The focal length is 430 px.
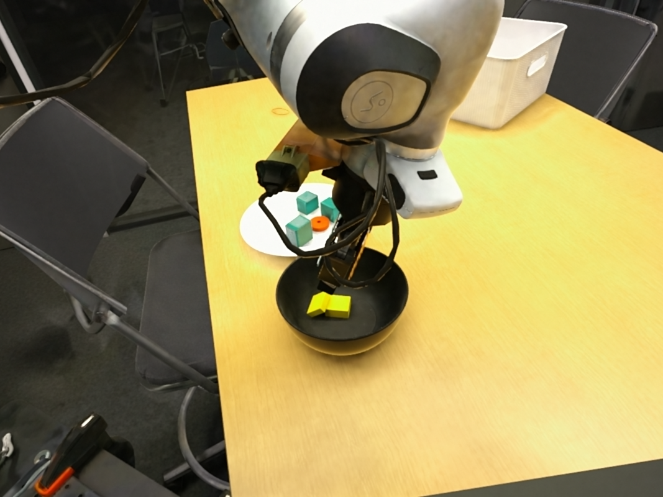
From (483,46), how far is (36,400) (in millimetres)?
2009

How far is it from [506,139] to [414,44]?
75.8 centimetres

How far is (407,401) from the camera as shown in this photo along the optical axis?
1.663 feet

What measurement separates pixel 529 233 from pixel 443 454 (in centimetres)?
41.2

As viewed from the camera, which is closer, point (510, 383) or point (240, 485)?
point (240, 485)

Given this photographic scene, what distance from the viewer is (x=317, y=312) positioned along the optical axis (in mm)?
595

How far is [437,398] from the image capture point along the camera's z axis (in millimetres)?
508

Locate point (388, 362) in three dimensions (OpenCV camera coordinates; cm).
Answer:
(7.2, 14.4, 54.9)

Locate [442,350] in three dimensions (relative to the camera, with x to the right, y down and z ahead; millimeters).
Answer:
(142, 130, 558)

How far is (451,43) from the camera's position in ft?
1.041

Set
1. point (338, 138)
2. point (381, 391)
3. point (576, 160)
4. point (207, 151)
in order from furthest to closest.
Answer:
point (207, 151) > point (576, 160) > point (381, 391) > point (338, 138)

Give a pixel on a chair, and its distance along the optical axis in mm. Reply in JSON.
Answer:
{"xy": [15, 186], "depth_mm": 710}

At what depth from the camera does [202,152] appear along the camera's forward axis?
3.359ft

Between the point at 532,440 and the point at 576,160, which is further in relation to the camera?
the point at 576,160

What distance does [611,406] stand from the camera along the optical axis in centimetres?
48.9

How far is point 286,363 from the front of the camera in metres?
0.556

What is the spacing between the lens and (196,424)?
1.572 metres

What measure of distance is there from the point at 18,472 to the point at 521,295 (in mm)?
726
